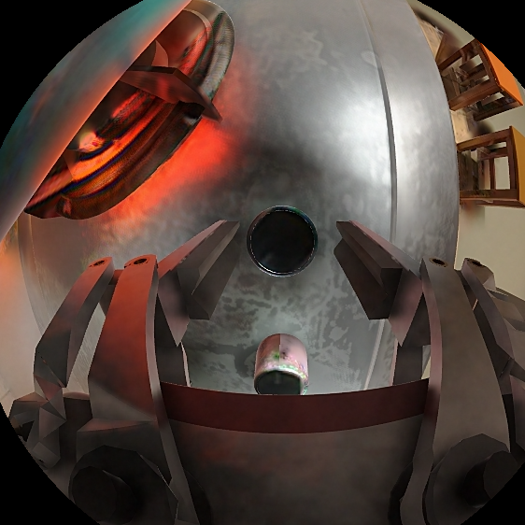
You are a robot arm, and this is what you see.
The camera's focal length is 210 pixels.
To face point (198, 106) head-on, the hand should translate 5.4 centimeters left and 8.3 centimeters up.
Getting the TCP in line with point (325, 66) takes 2.9 centimeters right and 12.9 centimeters up.
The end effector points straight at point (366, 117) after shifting 5.8 centimeters right and 8.4 centimeters up.
